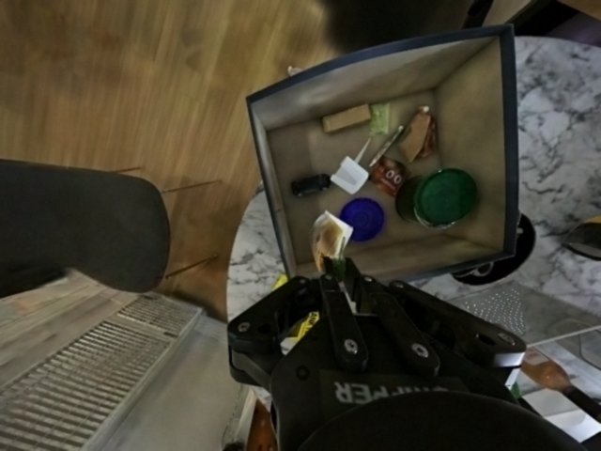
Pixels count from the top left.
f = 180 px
**Question:** Estimate how far the light green packet near column 377, row 115 lies from the chair near column 111, row 220 in the physical scene. Give it in centimeters.
**Answer:** 88 cm

**Question:** Estimate how far the small packet near column 338, row 235 lies from the surface at column 163, row 226 in the physical scene. Give it in centimeters.
**Answer:** 72 cm

**Question:** Estimate how far the surface at column 460, row 177 lies from the surface at column 247, row 101 in the physical scene. Give it in centimeters.
**Answer:** 31 cm

